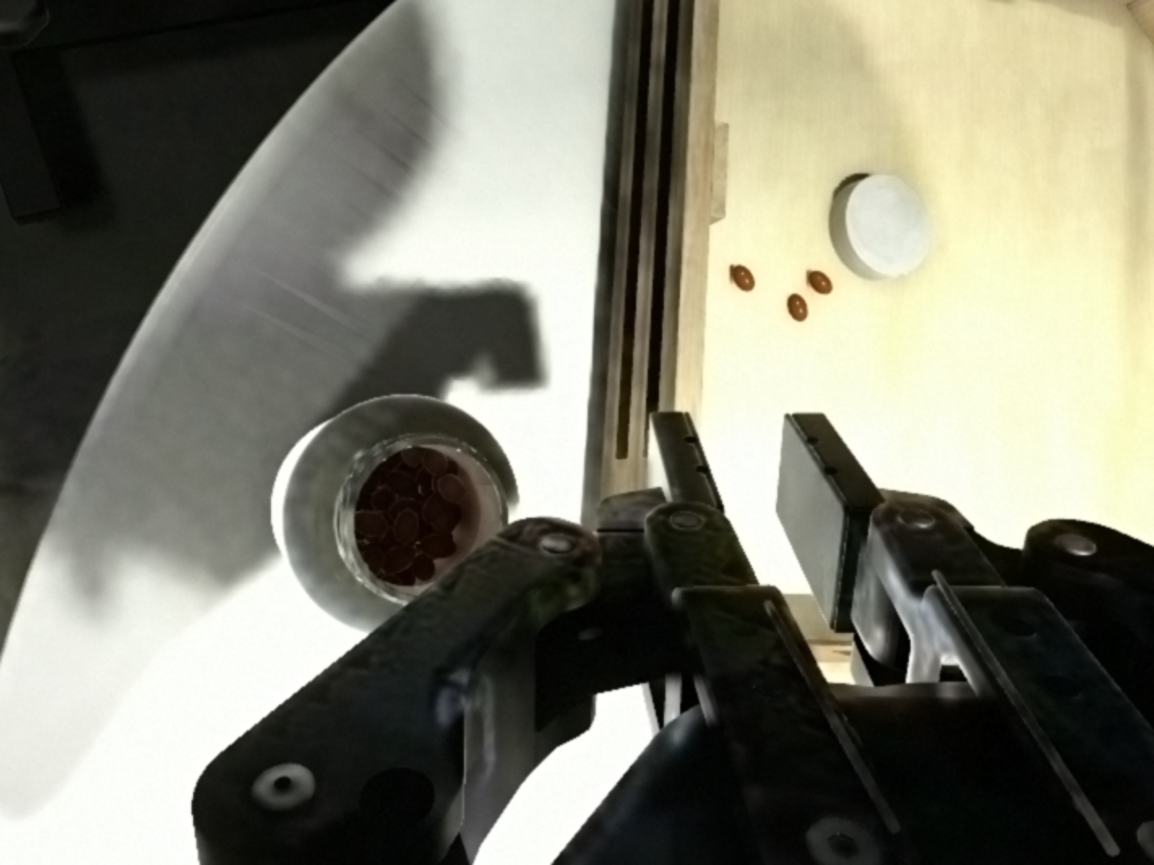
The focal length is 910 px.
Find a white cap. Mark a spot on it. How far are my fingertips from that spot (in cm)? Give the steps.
Where the fingertips would meet: pixel (732, 463), depth ≈ 17.0 cm
White cap: pixel (899, 228), depth ≈ 34.4 cm
Forward = object depth - fingertip depth = 34.4 - 17.0 = 17.4 cm
Right of the fingertips ≈ 10.1 cm
Down from the fingertips ≈ -6.6 cm
Total distance = √(forward² + right² + down²) = √(17.4² + 10.1² + (-6.6)²) = 21.2 cm
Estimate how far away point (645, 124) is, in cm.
31.4
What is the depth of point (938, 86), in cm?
37.3
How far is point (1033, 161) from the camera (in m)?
0.384
